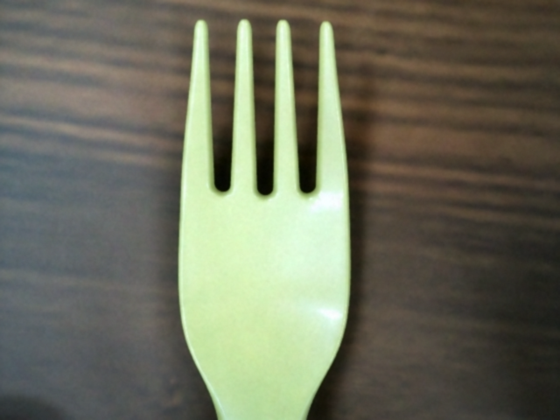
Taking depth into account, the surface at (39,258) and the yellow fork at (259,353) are 37 mm apart.
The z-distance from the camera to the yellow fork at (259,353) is 82 mm.
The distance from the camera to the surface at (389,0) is 78 mm.
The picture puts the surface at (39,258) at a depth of 85 mm.
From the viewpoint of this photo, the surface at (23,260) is 86 mm away.
